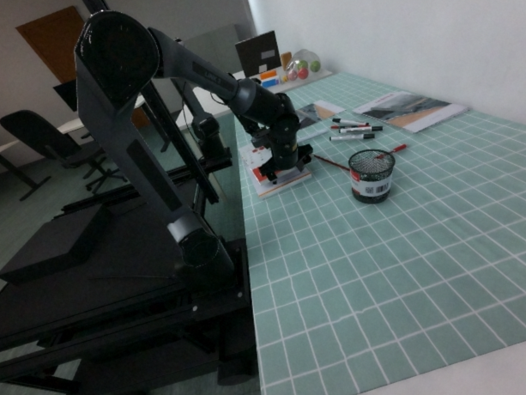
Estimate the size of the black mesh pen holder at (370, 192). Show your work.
Physical size ≈ 12.8 cm
Opposite edges: (371, 149), (371, 204)
Size in pixels = 204 - 149 = 55 px
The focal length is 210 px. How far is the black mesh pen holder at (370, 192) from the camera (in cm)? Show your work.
Distance from the camera = focal length · physical size / size in pixels = 210 · 12.8 / 55 = 48.9 cm
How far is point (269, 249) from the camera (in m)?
0.48
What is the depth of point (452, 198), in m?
0.45
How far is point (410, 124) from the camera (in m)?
0.68
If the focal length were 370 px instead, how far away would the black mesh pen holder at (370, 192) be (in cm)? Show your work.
Distance from the camera = focal length · physical size / size in pixels = 370 · 12.8 / 55 = 86.1 cm
